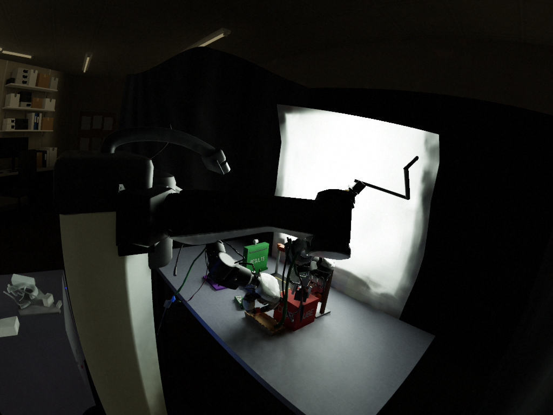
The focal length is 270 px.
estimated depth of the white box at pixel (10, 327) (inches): 23
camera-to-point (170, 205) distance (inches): 19
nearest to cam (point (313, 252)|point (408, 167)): point (313, 252)
